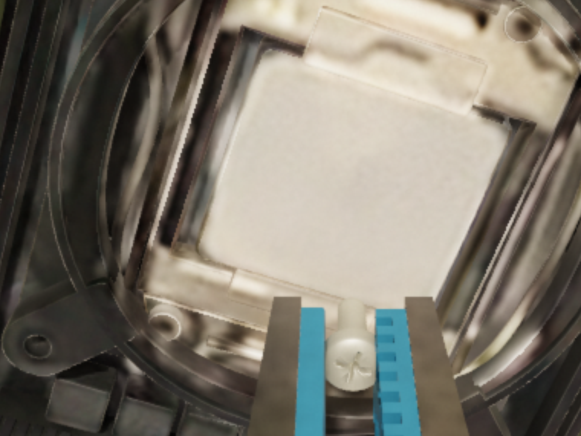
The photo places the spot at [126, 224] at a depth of 179 mm.
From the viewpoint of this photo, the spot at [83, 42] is 166 mm away.
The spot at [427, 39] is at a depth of 157 mm.
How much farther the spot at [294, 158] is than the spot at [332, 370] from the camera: 30 mm.
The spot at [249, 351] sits 183 mm from the camera.
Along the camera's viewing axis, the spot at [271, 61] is 159 mm out.
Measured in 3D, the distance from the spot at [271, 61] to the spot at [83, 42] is 30 mm.
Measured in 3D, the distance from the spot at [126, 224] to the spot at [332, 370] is 57 mm.
